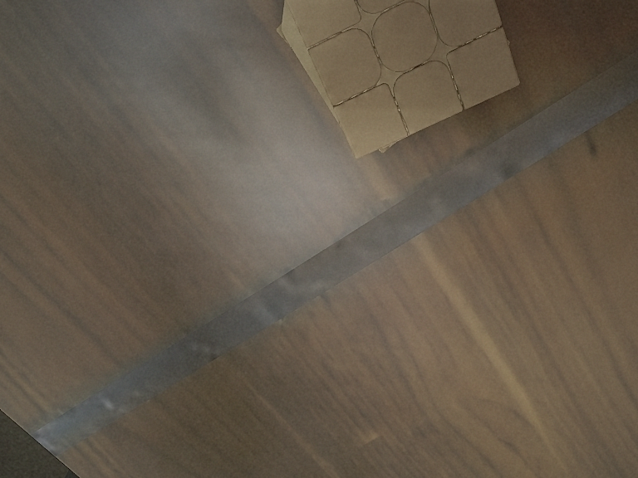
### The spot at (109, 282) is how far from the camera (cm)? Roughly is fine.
24 centimetres.

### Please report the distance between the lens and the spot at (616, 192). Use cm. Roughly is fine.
The depth is 23 centimetres.

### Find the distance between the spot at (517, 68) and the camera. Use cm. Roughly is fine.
I'd say 21 centimetres.

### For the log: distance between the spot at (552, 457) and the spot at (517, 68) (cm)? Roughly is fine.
About 21 centimetres.

